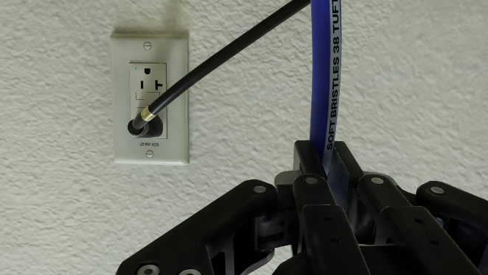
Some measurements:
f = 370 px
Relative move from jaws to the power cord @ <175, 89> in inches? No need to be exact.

left 3 inches, up 0 inches, forward 4 inches

